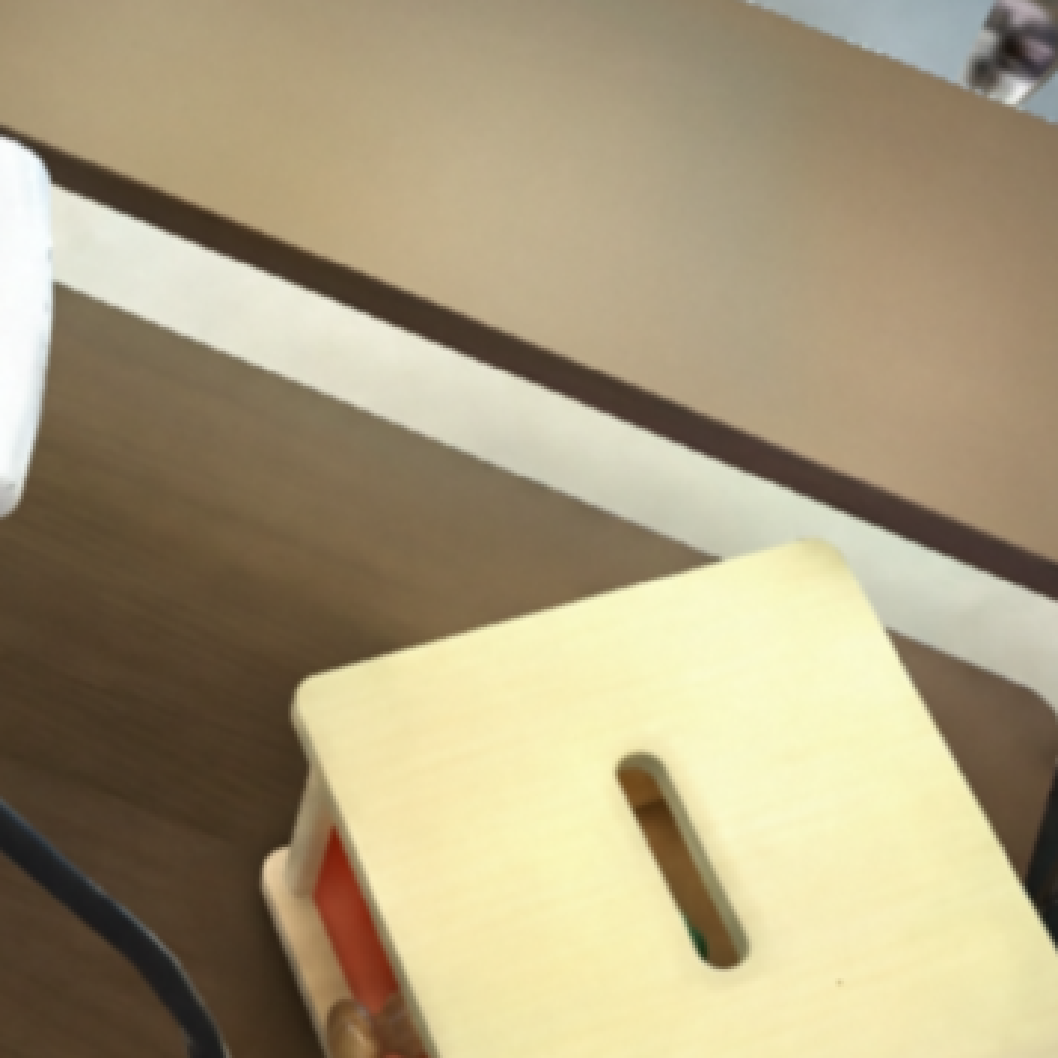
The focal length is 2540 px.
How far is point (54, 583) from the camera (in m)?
0.75
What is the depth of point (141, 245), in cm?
170.3
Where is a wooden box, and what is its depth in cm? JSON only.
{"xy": [429, 750], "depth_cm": 61.1}
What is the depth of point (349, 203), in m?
0.68
